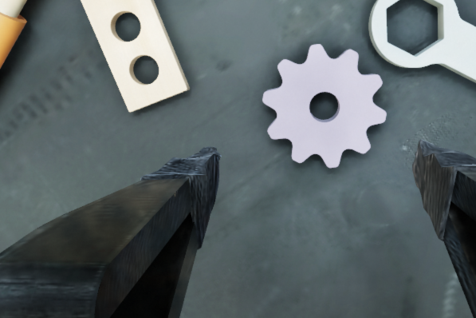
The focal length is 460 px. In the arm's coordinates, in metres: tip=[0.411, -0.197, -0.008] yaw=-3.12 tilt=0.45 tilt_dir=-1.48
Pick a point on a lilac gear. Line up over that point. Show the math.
Lilac gear: pixel (317, 133)
Where the gripper would land: (313, 130)
Error right in the picture ~ 0.002 m
Error up in the picture ~ -0.002 m
Picture right, in the arm's axes = (cos(yaw), sin(yaw)) = (cos(-3.12), sin(-3.12)) = (-1.000, -0.022)
Picture up, in the arm's axes = (-sin(yaw), cos(yaw)) = (0.022, -1.000)
Move = error right * picture right + error up * picture up = 0.002 * (-1.000, -0.022) + (-0.002) * (0.022, -1.000) = (-0.002, 0.002) m
Goal = tip + move = (0.411, -0.197) + (-0.002, 0.002) = (0.409, -0.195) m
Distance to move = sqrt((-0.002)**2 + 0.002**2) = 0.003 m
Lined up before moving (within 0.02 m)? 0.003 < 0.02, so yes
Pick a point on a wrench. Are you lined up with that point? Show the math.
Wrench: pixel (460, 57)
Where the gripper would land: (313, 130)
Error right in the picture ~ 0.063 m
Error up in the picture ~ 0.032 m
Picture right, in the arm's axes = (cos(yaw), sin(yaw)) = (cos(-3.12), sin(-3.12)) = (-1.000, -0.022)
Picture up, in the arm's axes = (-sin(yaw), cos(yaw)) = (0.022, -1.000)
Move = error right * picture right + error up * picture up = 0.063 * (-1.000, -0.022) + 0.032 * (0.022, -1.000) = (-0.062, -0.033) m
Goal = tip + move = (0.411, -0.197) + (-0.062, -0.033) = (0.349, -0.230) m
Distance to move = sqrt((-0.062)**2 + (-0.033)**2) = 0.070 m
Lined up (within 0.02 m)? 0.070 >= 0.02, so no
